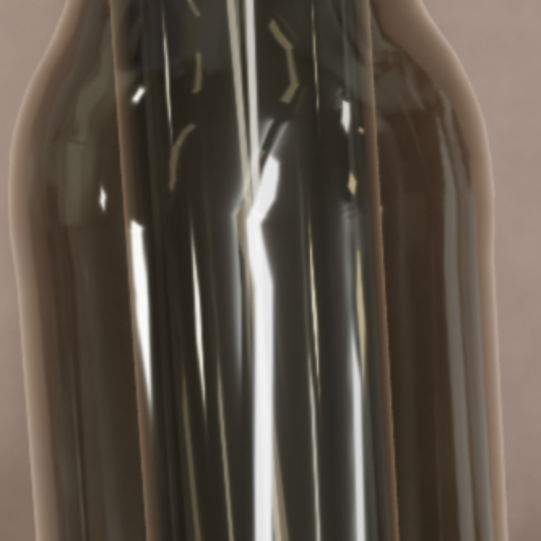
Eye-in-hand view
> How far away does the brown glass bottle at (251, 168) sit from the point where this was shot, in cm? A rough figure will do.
13 centimeters
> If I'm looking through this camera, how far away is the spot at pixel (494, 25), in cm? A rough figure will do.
18 centimeters
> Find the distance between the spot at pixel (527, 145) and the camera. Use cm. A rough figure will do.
18 centimeters
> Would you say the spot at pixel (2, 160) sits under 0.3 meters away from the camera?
yes
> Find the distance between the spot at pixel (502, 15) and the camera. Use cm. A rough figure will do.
18 centimeters
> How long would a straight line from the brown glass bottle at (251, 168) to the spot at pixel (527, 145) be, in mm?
61 millimeters
